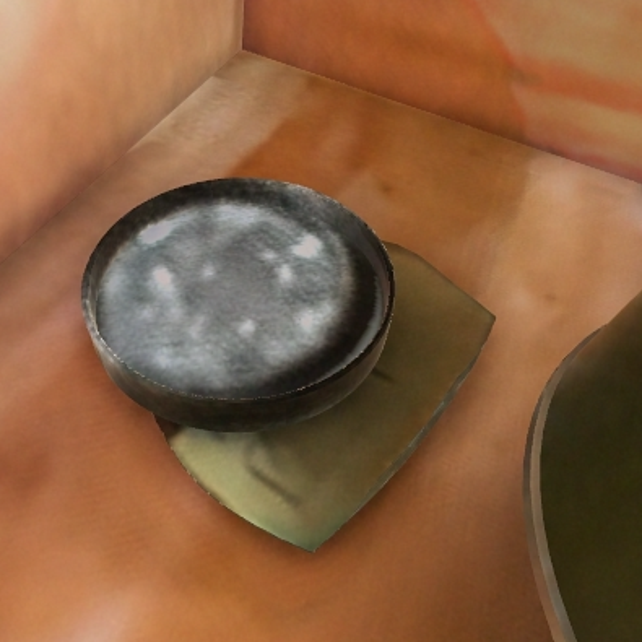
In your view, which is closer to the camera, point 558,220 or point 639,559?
point 639,559

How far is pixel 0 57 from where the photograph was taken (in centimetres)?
15.1

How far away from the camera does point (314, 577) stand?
0.465 feet

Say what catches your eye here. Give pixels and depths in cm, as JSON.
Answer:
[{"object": "flat olive-green scrap", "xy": [314, 499], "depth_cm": 14.4}, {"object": "small round lid", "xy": [285, 309], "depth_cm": 17.5}]

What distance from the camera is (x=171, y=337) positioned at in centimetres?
16.5

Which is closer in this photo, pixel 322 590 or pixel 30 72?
pixel 322 590

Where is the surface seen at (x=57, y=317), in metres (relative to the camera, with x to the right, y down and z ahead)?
(-0.082, -0.001, 0.175)

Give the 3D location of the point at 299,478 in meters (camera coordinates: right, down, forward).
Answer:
(-0.005, 0.040, 0.147)

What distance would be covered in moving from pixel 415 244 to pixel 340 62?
11.6 centimetres

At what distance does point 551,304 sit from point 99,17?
7.27 inches

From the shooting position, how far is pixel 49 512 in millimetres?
141

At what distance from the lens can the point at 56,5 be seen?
6.39 inches

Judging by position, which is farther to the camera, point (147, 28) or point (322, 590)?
point (147, 28)

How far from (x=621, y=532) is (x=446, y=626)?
0.086 m

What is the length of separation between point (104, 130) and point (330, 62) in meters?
0.124

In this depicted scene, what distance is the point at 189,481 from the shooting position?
0.151 meters

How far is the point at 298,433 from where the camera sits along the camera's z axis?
155 millimetres

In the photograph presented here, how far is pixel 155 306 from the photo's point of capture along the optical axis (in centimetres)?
17.2
